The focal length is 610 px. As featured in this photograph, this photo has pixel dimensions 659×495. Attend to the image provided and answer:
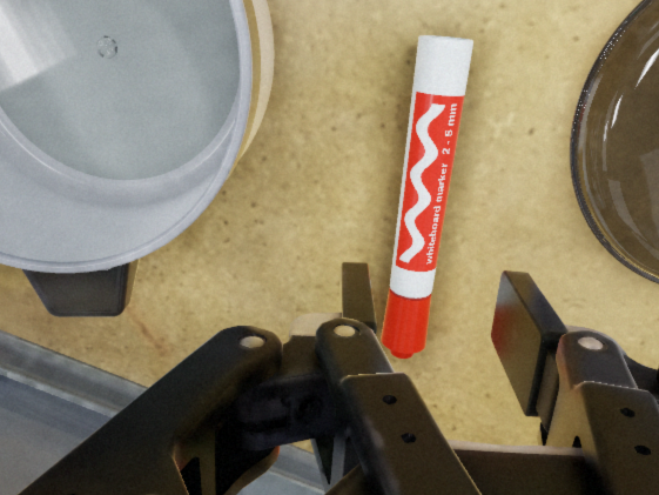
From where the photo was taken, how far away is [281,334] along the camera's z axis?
258 millimetres

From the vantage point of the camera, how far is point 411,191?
0.21 m

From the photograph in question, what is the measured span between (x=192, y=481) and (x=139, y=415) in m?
0.02

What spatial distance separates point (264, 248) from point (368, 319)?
0.385 feet

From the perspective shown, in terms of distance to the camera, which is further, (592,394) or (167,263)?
(167,263)

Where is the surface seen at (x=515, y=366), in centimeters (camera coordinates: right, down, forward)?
(4.5, 2.9, 14.8)

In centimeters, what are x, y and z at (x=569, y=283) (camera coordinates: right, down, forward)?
(9.5, 1.4, 24.0)

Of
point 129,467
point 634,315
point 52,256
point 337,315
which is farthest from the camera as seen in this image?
point 634,315

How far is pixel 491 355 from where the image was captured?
0.25m

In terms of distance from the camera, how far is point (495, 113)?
0.22 meters

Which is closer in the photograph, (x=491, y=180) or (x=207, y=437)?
(x=207, y=437)

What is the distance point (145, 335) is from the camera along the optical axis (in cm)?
26.3

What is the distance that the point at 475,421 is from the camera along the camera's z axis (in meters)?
0.27

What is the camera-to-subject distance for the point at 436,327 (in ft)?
0.82

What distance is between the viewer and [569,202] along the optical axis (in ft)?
0.75

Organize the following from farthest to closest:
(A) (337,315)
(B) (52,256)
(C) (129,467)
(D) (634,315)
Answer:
(D) (634,315) → (B) (52,256) → (A) (337,315) → (C) (129,467)

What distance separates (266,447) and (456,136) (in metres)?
0.13

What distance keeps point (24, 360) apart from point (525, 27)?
242mm

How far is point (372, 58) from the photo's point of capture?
21.5cm

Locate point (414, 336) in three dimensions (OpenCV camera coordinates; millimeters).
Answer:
(32, 34, 234)

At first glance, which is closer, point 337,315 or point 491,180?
point 337,315

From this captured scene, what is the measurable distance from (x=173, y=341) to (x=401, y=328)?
0.10 meters

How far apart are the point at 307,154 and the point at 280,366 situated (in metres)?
0.13
